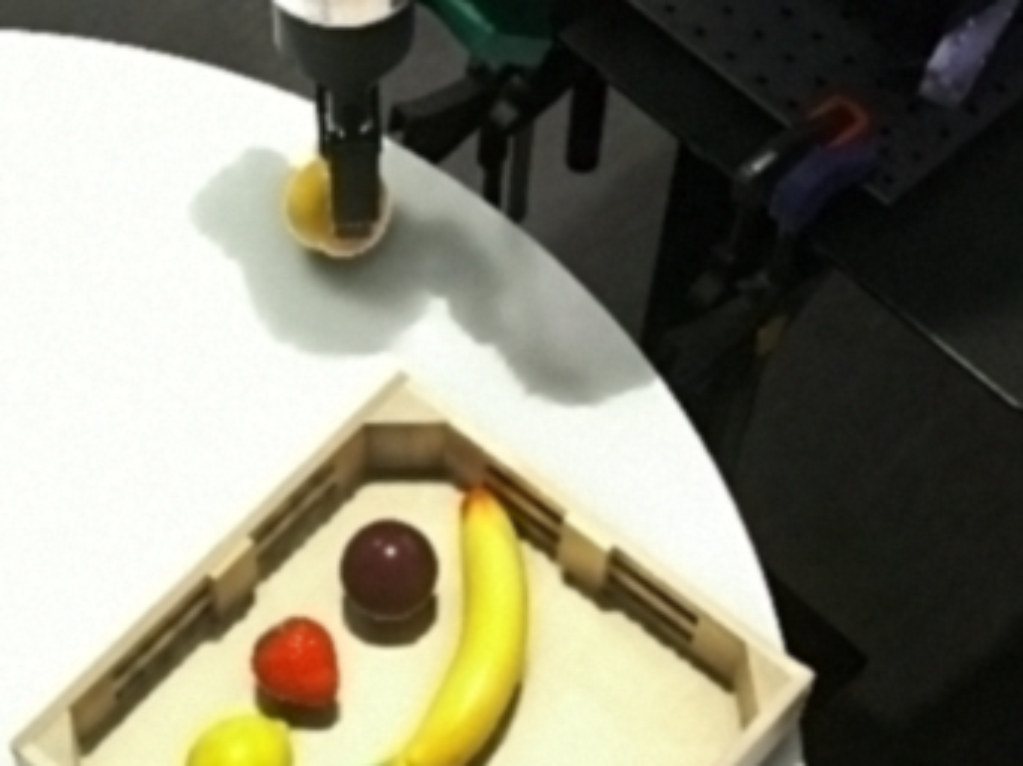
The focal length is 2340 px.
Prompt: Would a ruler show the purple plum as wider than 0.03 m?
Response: Yes.

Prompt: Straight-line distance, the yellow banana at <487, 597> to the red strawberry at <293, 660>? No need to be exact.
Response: 0.1 m.

